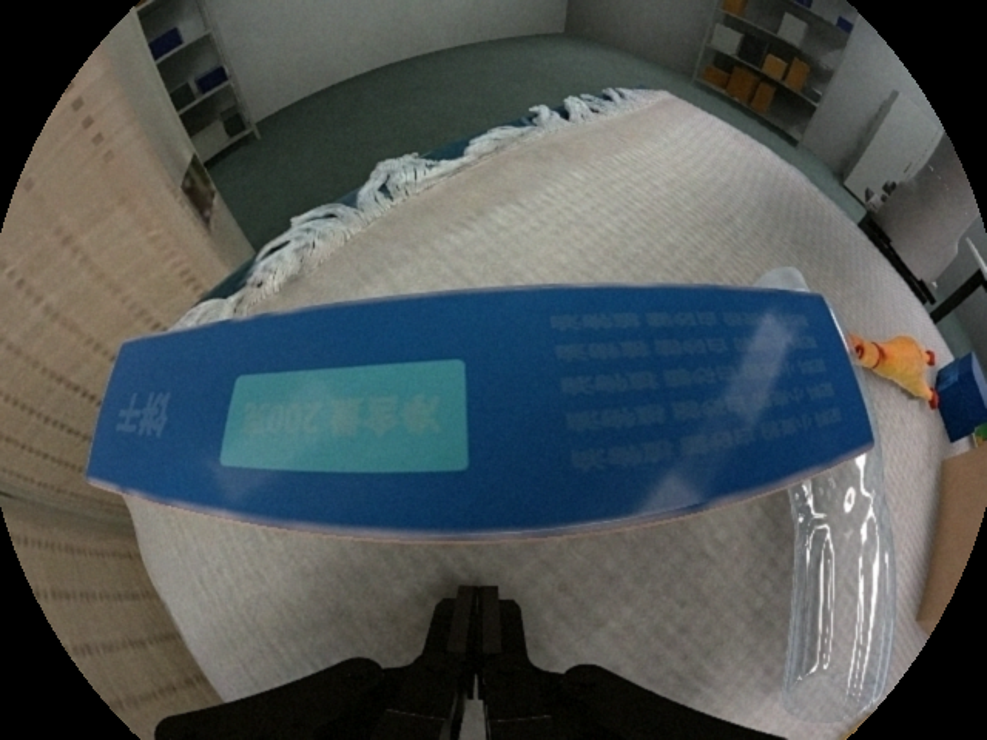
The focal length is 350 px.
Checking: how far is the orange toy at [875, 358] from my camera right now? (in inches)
5.9in
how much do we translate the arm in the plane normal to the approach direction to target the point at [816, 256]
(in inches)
right: 11.8in and up: 7.4in
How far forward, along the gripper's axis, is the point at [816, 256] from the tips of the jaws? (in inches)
4.3in
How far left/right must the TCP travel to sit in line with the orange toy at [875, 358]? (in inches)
right: 11.3in
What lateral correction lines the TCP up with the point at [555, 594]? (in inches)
right: 1.2in
